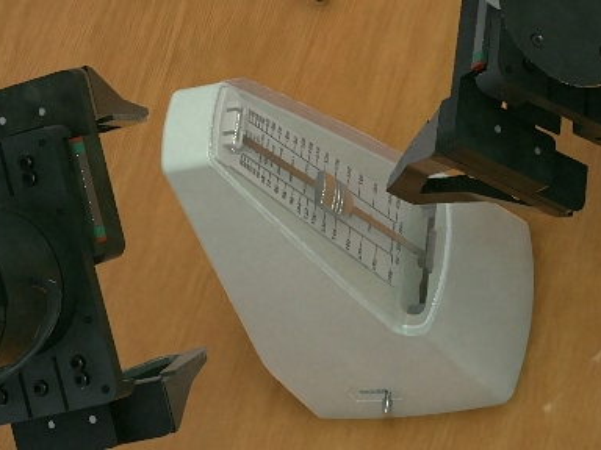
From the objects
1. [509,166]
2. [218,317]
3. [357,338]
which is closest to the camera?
[509,166]

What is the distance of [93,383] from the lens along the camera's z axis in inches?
44.06

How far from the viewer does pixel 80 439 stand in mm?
1152

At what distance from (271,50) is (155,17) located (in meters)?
0.080

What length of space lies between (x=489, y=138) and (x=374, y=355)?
233mm

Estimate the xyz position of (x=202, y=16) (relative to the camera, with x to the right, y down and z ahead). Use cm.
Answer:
(-4.9, -10.5, 155.0)

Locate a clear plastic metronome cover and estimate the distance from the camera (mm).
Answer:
(340, 194), 1272 mm

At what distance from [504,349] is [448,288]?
0.151ft

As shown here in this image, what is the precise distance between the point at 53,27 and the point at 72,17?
1.2 centimetres

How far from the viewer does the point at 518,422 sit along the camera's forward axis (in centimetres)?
134.4

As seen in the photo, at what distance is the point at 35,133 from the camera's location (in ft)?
3.661

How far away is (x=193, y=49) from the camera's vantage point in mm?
1543

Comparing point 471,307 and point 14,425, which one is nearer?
point 14,425

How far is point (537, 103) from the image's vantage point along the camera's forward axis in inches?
43.93

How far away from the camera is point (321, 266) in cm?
128.2

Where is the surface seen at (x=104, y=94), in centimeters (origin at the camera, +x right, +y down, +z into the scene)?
(-7.3, -4.9, 115.2)

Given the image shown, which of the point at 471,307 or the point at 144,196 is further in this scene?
the point at 144,196

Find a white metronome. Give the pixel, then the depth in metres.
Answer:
(240, 241), 1.277 metres

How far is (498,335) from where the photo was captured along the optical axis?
134.2 cm
